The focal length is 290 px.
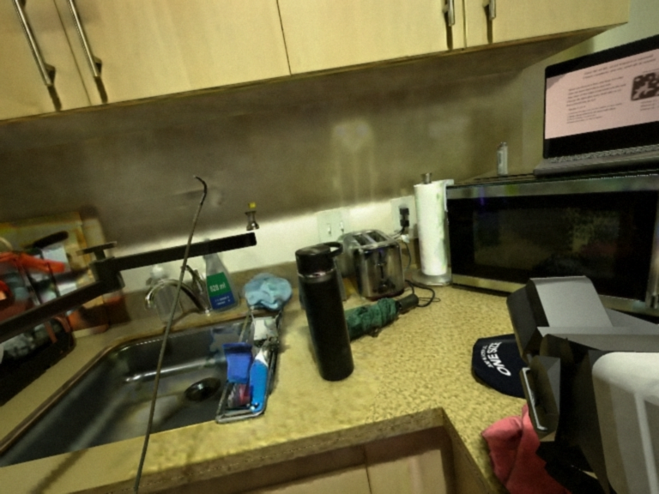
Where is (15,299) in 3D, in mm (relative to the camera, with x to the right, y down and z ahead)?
(-954, 160, 887)

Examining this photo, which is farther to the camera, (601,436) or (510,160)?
(510,160)

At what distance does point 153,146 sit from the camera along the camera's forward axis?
0.923m

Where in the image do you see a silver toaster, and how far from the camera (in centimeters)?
(365, 265), 81.8 centimeters

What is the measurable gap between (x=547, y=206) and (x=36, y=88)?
1.078 meters

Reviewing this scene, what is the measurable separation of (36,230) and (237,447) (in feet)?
3.195

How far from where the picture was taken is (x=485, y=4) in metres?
0.622

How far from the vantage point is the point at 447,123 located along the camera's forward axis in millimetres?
996

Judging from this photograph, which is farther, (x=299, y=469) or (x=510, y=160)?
(x=510, y=160)

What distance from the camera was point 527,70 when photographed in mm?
980

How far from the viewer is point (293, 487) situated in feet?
1.726

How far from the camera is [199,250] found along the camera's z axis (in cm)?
46.0

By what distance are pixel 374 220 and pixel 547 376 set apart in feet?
3.032

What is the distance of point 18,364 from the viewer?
0.822 m

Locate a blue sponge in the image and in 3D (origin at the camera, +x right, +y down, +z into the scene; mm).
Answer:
[238, 352], at (-209, 242, 668)

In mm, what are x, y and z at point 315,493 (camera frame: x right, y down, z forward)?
(-26, 451, 535)

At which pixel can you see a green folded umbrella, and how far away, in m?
[374, 321], 0.685 m

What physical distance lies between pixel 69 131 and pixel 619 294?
4.408ft

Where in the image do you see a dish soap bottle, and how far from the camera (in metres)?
[219, 292], 0.946 metres

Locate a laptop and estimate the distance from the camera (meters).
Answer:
(606, 117), 0.718 meters

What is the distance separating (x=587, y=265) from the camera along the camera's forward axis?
60.5 centimetres

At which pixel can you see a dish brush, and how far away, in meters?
[256,387], 0.535 meters

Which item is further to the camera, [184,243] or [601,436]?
[184,243]
